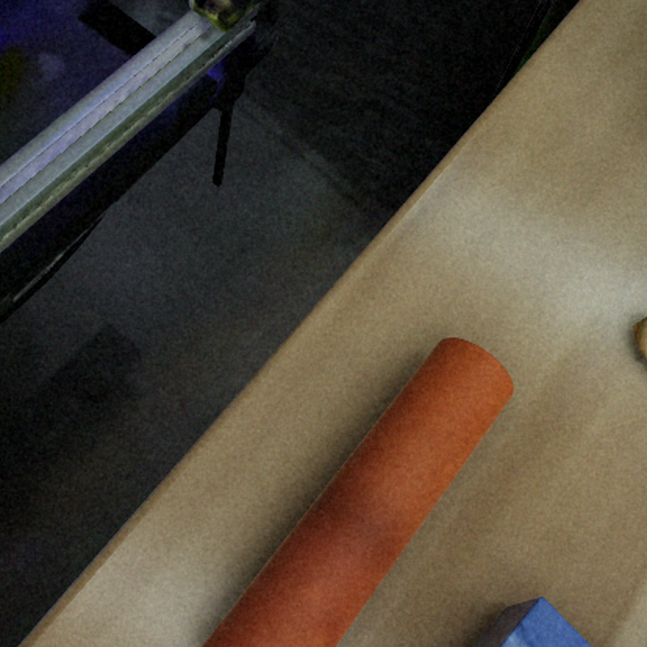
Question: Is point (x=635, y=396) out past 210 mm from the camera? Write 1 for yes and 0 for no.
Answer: 1

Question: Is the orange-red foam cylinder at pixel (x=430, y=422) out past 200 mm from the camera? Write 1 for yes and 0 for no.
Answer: 1

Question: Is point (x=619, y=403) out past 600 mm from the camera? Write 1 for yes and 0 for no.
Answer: 0

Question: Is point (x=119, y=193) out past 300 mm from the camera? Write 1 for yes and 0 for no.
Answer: 1

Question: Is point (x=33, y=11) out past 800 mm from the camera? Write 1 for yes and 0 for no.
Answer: 0

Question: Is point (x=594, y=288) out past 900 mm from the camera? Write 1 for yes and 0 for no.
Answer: 0

